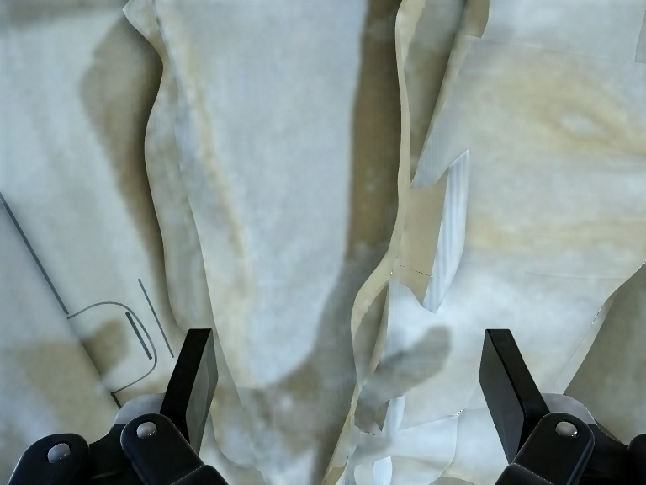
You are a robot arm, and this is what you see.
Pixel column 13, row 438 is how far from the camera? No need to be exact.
around 18 centimeters
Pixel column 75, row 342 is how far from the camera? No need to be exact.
around 24 centimeters
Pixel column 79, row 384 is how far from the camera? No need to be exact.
around 23 centimeters
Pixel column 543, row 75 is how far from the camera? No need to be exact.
around 14 centimeters
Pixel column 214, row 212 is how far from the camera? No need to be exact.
around 17 centimeters
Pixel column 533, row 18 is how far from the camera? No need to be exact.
around 13 centimeters
